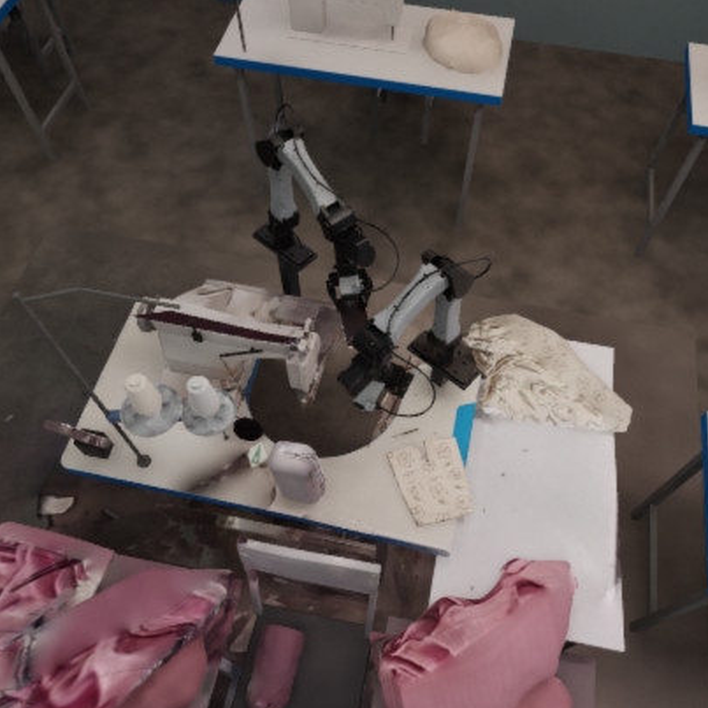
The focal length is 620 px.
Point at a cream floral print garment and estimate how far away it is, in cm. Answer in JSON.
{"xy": [447, 498], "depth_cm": 167.2}
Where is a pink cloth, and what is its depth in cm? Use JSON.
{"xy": [271, 694], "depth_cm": 166.0}
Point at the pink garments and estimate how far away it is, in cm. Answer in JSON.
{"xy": [11, 606], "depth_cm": 150.3}
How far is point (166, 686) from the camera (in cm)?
147.0
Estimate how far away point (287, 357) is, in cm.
164.8
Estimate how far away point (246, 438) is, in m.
1.735
